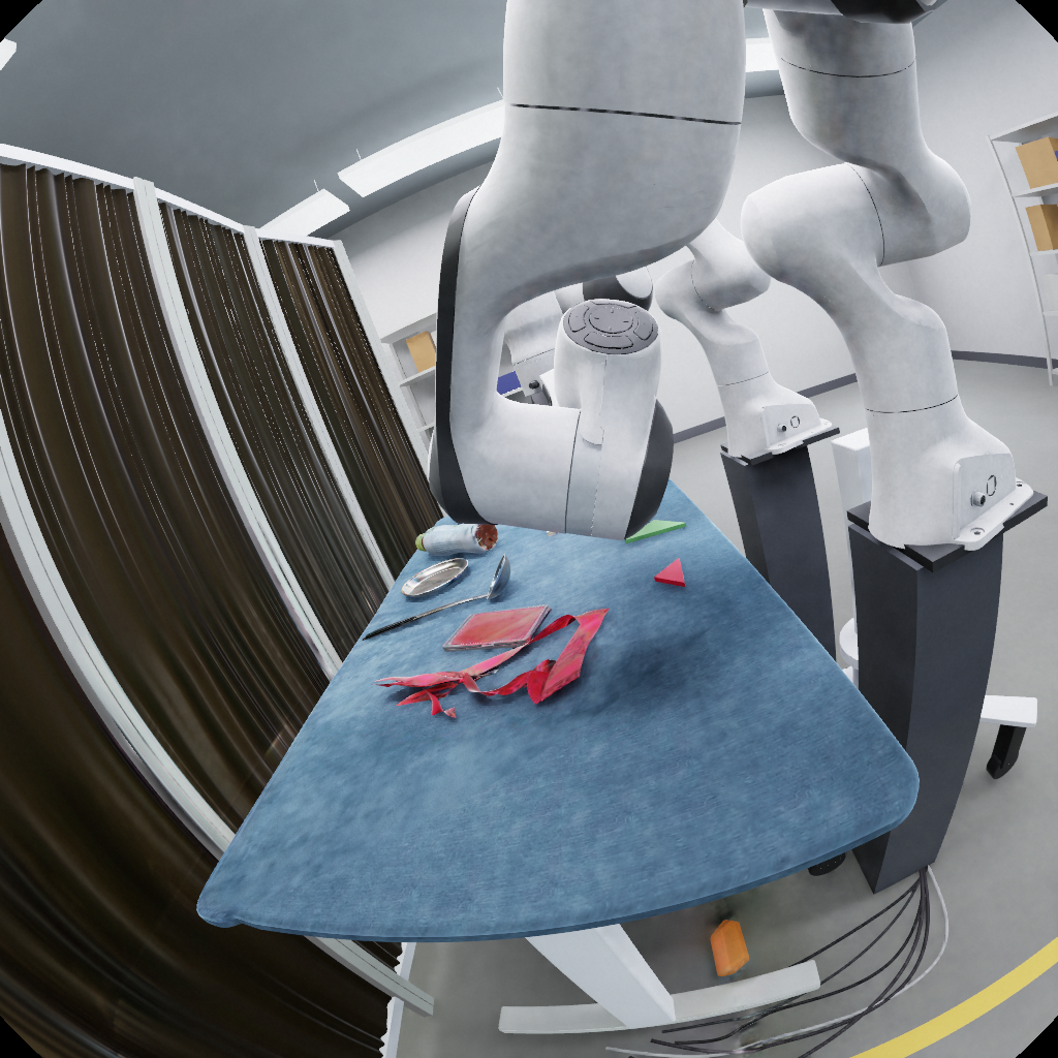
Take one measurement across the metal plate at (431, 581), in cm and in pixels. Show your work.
Actual span ≈ 13.2 cm
Edge pixels: (404, 594), (467, 562)
Apparent span = sqrt((467 - 404)^2 + (594 - 562)^2) = 71 px
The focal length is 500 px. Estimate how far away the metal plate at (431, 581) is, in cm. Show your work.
Depth = focal length * actual span / apparent span = 500 * 13.2 / 71 = 93.0 cm
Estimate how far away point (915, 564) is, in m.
0.387
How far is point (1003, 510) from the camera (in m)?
0.352
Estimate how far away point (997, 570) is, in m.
0.374
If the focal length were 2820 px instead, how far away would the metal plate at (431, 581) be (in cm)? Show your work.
Depth = focal length * actual span / apparent span = 2820 * 13.2 / 71 = 524.3 cm
